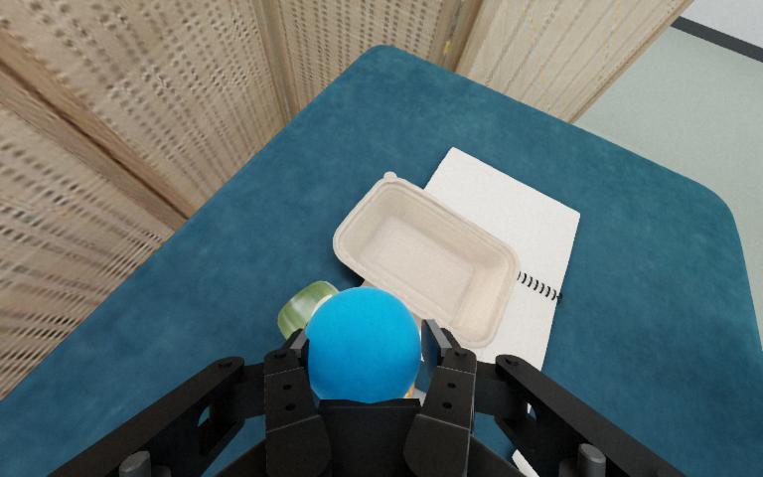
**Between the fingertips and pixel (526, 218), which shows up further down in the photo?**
The fingertips

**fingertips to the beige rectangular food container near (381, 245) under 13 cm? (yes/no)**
No

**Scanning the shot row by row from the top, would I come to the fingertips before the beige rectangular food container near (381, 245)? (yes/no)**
No

